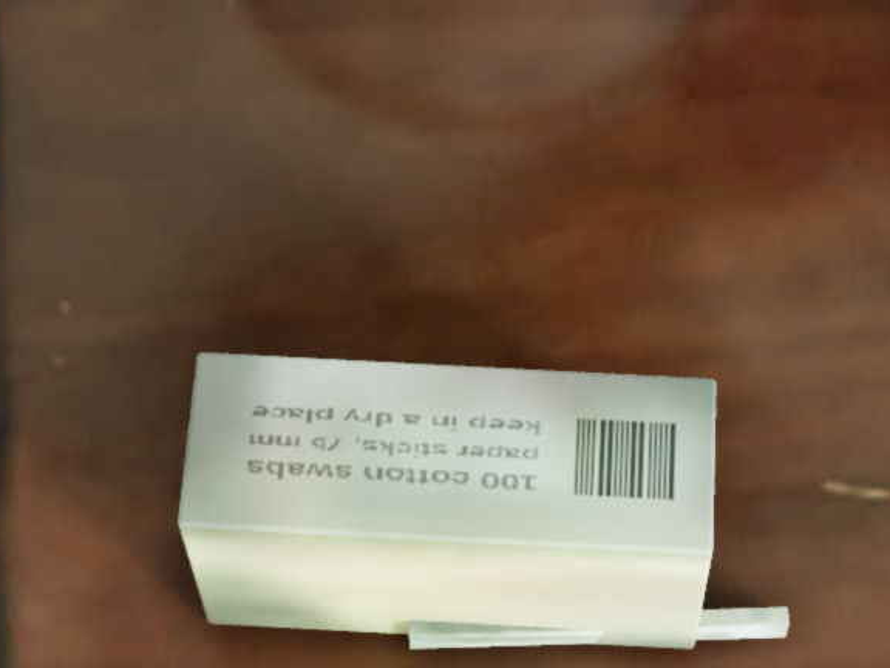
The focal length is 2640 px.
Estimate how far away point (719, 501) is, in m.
0.566
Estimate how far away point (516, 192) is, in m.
0.599
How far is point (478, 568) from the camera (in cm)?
51.4
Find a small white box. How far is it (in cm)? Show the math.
Pixel: (383, 535)
Opposite edges: (180, 494), (713, 521)
Span in pixels = √((713 − 180)² + (521 − 494)²) = 534 px
Physical span ≈ 10.2 cm
Depth = focal length × physical span ÷ span in pixels = 2640 × 10.2 ÷ 534 = 50.4 cm
